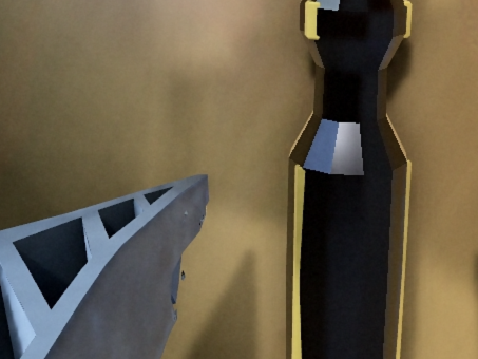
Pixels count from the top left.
> does the gripper need to shift right to line up with pixel x=213, y=139
(yes/no)
No
> does the gripper need to shift right to line up with pixel x=191, y=7
(yes/no)
No
> How far is pixel x=213, y=139 from me, looking through this camera in cm? Tell me briefly.
Somewhere near 15.6 centimeters.
> How far forward along the tool axis does pixel x=191, y=7 sit relative to the gripper's fingertips in cm? Tell me briefly.
Roughly 3.6 centimeters.
> gripper cam: up or down to line up with pixel x=191, y=7? Tell me briefly.
Up, in the camera frame.
